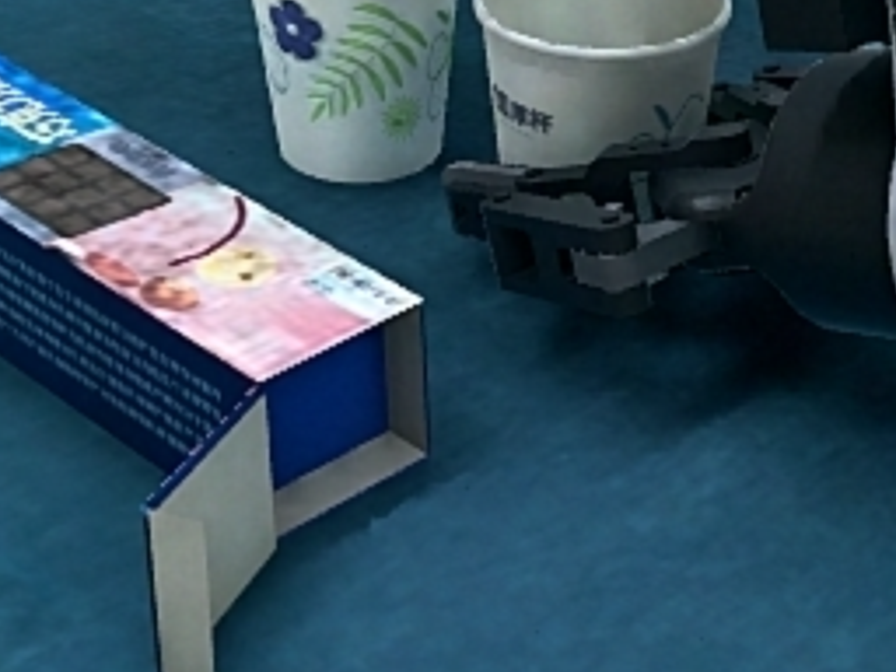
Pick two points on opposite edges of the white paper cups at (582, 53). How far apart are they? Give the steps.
Real size: about 6.5 cm
Edge pixels: (490, 70), (720, 30)
Size in pixels = sqrt((720 - 490)^2 + (70 - 30)^2) = 233 px
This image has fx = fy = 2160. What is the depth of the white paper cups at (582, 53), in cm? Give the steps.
Depth = focal length * real size / size in pixels = 2160 * 6.5 / 233 = 60.3 cm
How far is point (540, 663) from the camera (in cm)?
49.3
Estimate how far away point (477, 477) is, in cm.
55.2
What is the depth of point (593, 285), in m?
0.550
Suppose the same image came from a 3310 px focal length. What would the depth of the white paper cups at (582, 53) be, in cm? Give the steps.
Depth = focal length * real size / size in pixels = 3310 * 6.5 / 233 = 92.3 cm
